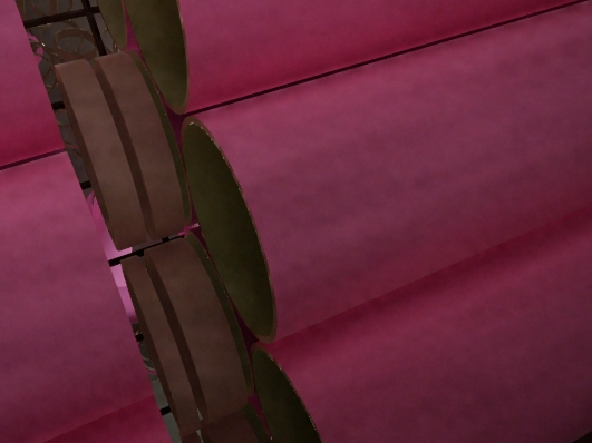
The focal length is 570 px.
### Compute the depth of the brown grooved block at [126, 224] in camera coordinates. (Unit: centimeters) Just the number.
14.4

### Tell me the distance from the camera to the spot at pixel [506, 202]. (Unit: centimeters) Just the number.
12.5

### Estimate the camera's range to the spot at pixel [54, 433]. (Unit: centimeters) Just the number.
10.1

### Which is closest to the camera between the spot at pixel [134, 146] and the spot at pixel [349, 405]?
spot at pixel [349, 405]

